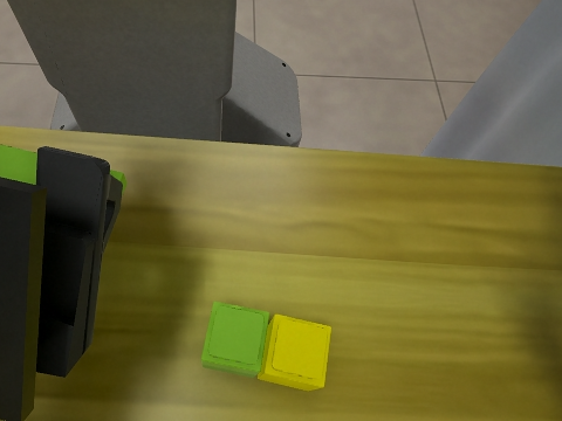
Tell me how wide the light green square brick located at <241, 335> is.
3.1 centimeters
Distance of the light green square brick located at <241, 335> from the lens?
21.9 centimeters
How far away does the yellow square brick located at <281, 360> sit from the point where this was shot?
21.4 centimeters
